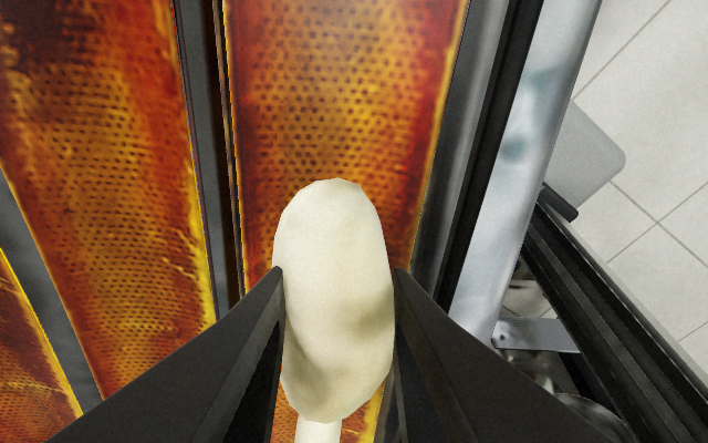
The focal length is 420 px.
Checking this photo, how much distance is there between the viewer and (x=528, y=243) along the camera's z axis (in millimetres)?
839

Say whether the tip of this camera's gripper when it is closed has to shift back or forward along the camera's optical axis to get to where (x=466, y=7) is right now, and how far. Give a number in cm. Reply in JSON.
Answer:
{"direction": "forward", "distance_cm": 3.2}

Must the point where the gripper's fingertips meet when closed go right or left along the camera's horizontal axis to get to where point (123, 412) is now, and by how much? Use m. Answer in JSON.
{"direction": "left", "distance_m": 0.026}

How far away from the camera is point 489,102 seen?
179mm

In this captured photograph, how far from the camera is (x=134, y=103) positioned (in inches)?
6.95

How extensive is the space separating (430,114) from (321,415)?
0.400 ft

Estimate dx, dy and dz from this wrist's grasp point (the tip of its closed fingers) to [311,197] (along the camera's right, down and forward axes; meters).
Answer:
(-0.007, -0.024, -0.012)

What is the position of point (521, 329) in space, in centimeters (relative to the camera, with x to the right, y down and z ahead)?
(44.8, 28.8, 112.8)

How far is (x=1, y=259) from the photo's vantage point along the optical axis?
8.77 inches

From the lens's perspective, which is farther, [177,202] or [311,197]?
[177,202]

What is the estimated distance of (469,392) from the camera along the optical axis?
61mm

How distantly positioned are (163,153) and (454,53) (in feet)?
0.429

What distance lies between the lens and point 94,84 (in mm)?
173

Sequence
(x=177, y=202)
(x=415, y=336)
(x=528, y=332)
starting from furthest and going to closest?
(x=528, y=332), (x=177, y=202), (x=415, y=336)

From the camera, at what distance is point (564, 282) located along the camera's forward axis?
0.714 meters

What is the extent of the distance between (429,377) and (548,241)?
803mm

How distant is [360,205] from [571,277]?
698 mm

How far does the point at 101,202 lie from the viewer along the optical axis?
20.8 cm

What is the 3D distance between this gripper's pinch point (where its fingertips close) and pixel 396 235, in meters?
0.098

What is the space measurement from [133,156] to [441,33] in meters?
0.144

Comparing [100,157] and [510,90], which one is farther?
[100,157]

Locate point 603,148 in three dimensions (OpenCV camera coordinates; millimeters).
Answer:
(551, -160, 932)

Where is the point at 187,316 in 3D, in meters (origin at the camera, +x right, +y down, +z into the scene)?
(-0.099, 0.056, 0.252)

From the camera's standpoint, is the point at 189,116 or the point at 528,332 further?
the point at 528,332

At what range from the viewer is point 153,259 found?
0.752 ft

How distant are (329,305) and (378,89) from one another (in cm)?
10.9

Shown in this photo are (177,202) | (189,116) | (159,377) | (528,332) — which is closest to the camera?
(159,377)
